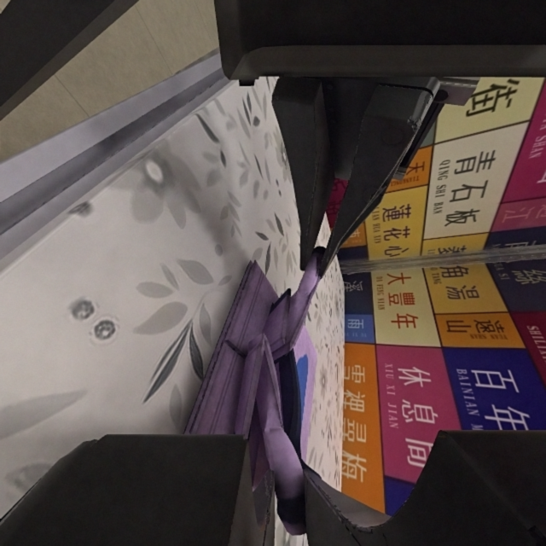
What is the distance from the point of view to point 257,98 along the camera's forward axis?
0.900 feet

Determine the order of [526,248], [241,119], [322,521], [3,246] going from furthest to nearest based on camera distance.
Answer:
[526,248] → [241,119] → [3,246] → [322,521]

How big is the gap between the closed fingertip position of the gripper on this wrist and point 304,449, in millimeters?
205

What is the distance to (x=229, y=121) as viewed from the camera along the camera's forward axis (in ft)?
0.70

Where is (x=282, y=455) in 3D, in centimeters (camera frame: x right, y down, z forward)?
(0.5, 8.5, 10.6)

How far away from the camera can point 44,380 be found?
0.279ft

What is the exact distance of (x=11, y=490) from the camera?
76 millimetres

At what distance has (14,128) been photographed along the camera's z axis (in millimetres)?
621

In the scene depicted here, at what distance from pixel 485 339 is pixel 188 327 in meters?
0.77

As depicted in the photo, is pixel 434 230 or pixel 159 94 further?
pixel 434 230

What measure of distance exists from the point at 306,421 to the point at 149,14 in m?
1.69

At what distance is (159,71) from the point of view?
1.08 m

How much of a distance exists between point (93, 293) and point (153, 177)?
2.93 inches

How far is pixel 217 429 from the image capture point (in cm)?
15.3

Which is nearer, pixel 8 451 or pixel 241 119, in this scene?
pixel 8 451

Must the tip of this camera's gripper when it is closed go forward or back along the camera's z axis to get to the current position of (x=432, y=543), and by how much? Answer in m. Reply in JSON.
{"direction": "back", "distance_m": 0.081}

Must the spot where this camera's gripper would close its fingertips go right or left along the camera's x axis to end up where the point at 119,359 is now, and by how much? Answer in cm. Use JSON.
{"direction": "left", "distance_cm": 8.0}

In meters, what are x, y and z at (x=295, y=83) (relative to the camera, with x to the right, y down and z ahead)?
(0.009, -0.079, 0.095)

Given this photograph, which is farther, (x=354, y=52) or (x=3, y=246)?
(x=3, y=246)

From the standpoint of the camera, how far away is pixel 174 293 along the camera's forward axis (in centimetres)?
14.2

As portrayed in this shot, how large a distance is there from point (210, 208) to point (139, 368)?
0.389 feet

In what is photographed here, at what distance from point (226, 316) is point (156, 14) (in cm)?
164.2

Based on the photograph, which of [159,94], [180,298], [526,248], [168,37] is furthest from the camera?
[168,37]

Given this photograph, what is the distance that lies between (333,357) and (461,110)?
60.8cm

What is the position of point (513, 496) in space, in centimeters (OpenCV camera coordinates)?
(2.0, 1.8, 1.9)

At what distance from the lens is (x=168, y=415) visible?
13.2cm

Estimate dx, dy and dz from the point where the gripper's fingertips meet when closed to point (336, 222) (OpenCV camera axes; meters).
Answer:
(0.033, -0.122, 0.035)
